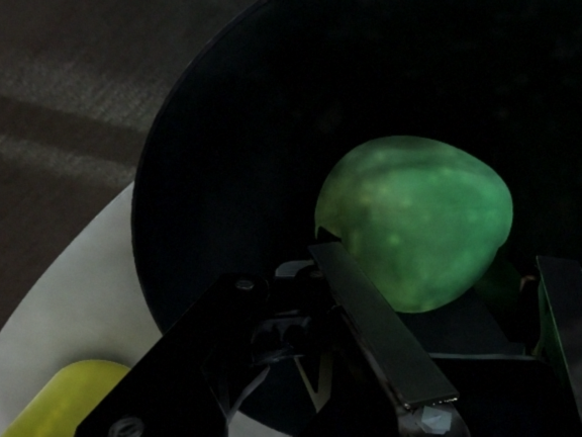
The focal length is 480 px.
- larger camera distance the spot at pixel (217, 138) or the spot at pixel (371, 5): spot at pixel (217, 138)
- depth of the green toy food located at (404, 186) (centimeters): 13
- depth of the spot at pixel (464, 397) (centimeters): 8
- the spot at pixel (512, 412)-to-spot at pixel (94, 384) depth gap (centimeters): 15
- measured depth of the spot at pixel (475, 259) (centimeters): 14
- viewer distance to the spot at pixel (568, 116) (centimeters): 16
